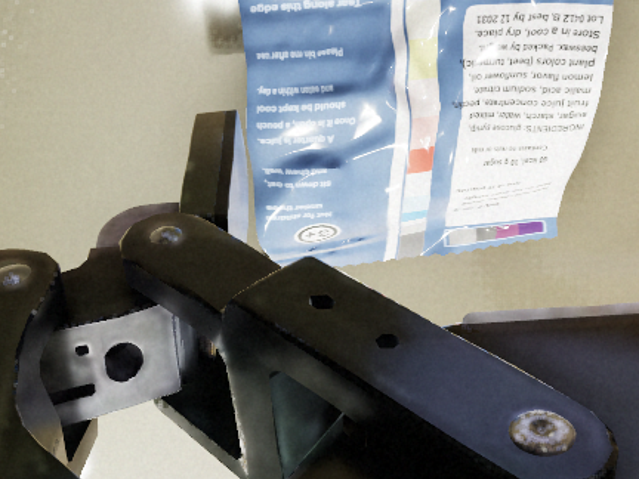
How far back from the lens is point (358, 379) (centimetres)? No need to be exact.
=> Point (358, 379) sits about 8 centimetres away.
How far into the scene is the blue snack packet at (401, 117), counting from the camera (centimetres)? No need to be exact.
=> Looks like 17 centimetres.
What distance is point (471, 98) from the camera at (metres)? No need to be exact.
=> 0.17 metres or so.
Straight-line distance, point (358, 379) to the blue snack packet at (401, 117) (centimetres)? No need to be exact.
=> That's roughly 9 centimetres.
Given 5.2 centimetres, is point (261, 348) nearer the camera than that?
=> nope
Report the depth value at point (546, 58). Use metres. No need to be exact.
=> About 0.16 metres from the camera.
